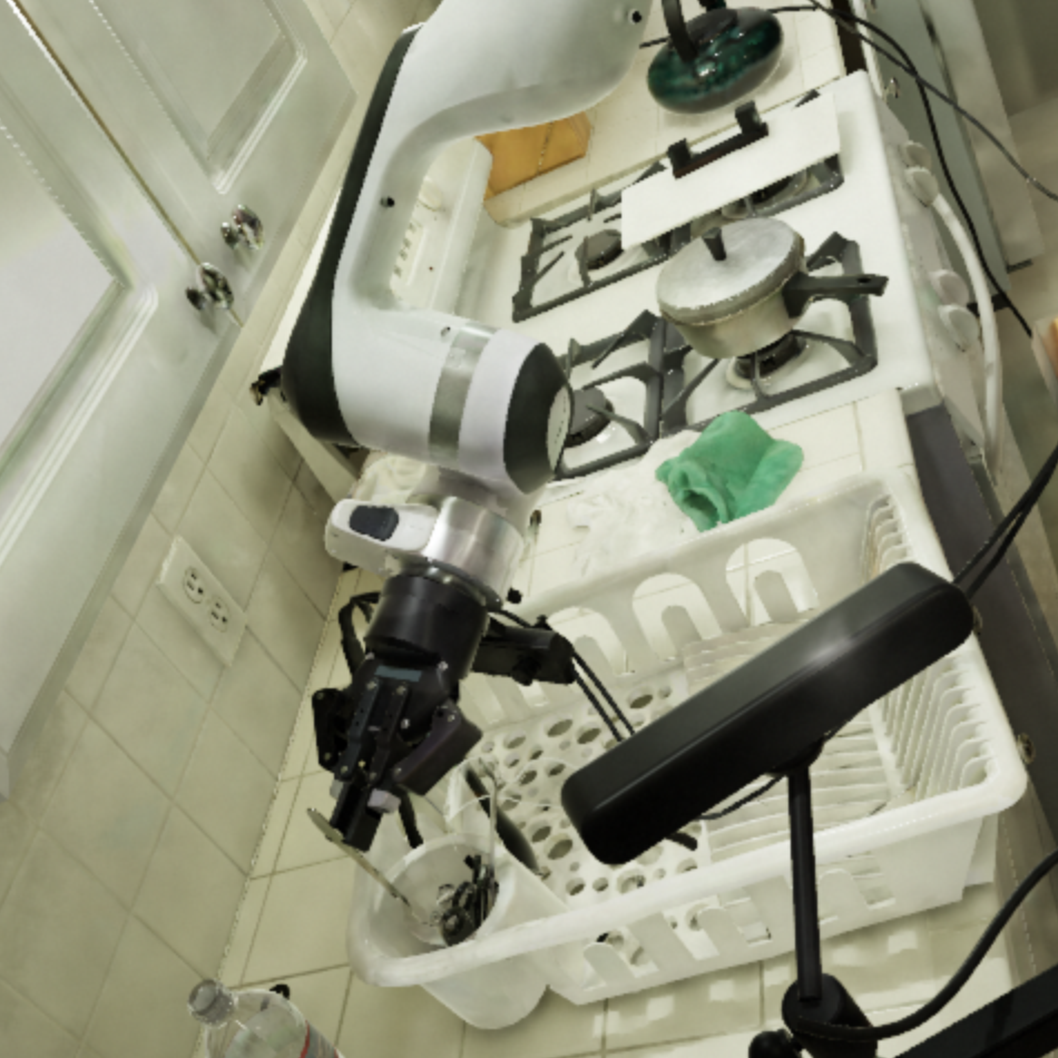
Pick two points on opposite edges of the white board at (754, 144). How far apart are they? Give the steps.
Physical span ≈ 29.5 cm
Edges: (621, 206), (834, 108)
Apparent span = √((834 - 621)² + (206 - 108)²) = 234 px
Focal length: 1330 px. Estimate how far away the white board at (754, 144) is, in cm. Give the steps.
Depth = focal length × physical span / apparent span = 1330 × 29.5 / 234 = 167.7 cm
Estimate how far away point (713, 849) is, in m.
0.922
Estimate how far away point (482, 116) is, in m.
0.748
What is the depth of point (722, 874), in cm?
78.5
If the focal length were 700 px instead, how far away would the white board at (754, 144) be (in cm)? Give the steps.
Depth = focal length × physical span / apparent span = 700 × 29.5 / 234 = 88.2 cm
